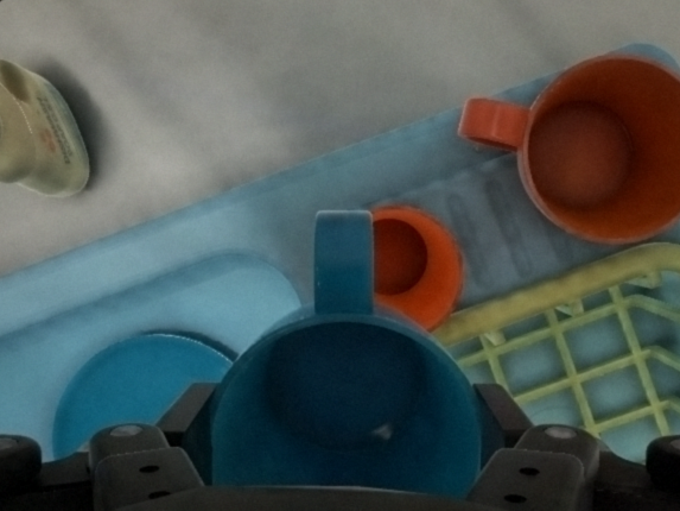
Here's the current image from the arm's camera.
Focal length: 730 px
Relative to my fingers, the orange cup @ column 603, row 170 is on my right.
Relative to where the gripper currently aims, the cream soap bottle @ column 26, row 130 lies 0.135 metres to the left and 0.079 metres up.
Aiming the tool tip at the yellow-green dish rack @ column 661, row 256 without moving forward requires 0.113 metres to the right and 0.030 metres up.
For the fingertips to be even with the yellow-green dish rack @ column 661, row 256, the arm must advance 0.098 metres.
